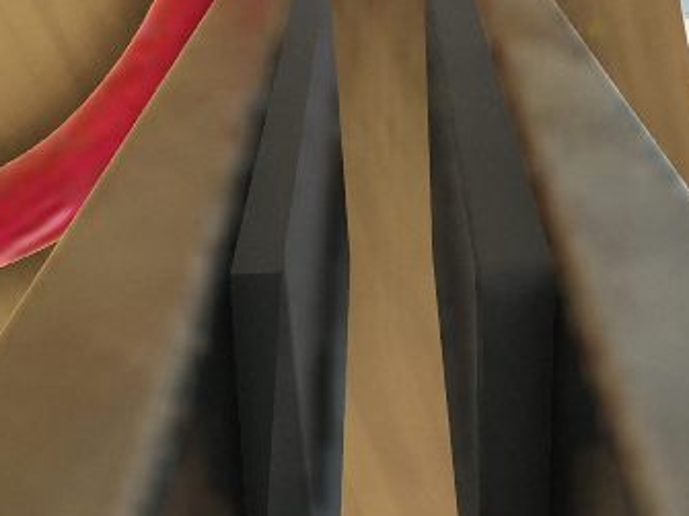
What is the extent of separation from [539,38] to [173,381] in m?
0.036

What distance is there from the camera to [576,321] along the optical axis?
0.037 meters

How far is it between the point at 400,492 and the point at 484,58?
87 mm

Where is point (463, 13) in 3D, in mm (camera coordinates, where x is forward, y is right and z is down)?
(70, 8, -16)

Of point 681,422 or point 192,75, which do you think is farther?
point 192,75

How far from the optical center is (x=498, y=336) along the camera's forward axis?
4.2cm

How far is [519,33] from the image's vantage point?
2.49 inches

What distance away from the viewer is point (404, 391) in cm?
13.2

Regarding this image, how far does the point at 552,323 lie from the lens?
0.138 ft

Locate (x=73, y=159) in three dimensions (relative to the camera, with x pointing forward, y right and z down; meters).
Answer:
(0.106, -0.026, -0.009)

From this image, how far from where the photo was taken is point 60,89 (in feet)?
0.372

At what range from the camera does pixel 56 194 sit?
4.21 inches

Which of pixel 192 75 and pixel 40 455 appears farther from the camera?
pixel 192 75

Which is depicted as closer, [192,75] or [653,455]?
[653,455]

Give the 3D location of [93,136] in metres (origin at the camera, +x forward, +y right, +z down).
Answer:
(0.105, -0.024, -0.012)

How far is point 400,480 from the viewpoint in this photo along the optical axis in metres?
0.138

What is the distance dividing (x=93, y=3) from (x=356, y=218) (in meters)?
0.035

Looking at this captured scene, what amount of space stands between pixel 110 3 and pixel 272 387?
0.075 meters

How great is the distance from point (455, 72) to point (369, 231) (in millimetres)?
61

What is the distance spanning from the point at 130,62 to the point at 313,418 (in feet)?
0.190

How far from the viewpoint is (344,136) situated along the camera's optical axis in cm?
11.5
